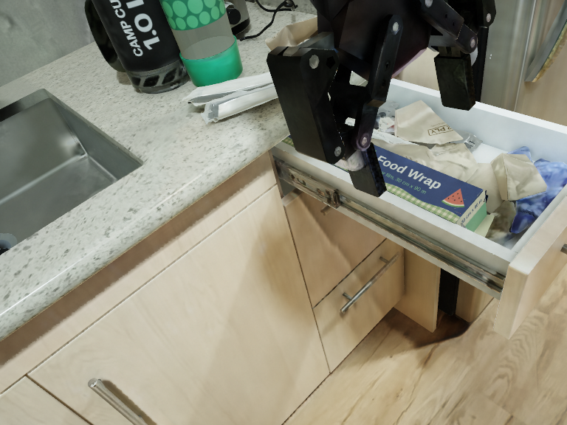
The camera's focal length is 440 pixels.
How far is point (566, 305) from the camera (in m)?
1.215
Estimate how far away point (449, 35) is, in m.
0.244
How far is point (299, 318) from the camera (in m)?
0.885
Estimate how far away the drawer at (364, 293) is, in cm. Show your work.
True size ≈ 27.8 cm
Edge pixels: (320, 341), (403, 253)
Apparent size = sqrt((403 - 320)^2 + (341 - 253)^2) = 121 px
Distance from the camera = focal length * true size / apparent size = 440 * 27.8 / 121 = 101.1 cm
